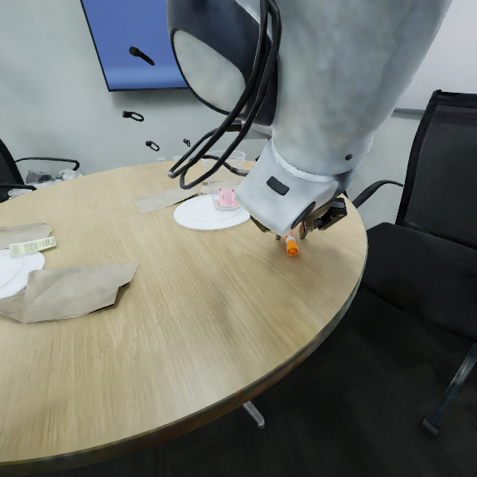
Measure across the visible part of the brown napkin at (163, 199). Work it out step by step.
Real size ~ 15.6 cm
Edge pixels: (136, 206), (197, 191)
Size in the image = sqrt((197 - 136)**2 + (206 - 191)**2) = 63 px
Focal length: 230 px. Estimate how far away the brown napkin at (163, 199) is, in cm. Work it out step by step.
Depth = focal length * real size / size in the image = 230 * 15.6 / 63 = 57.0 cm
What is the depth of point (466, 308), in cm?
60.7
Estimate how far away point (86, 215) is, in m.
0.537
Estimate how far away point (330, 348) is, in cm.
101.3
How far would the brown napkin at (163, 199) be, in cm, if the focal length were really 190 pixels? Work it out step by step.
Depth = focal length * real size / size in the image = 190 * 15.6 / 63 = 47.0 cm
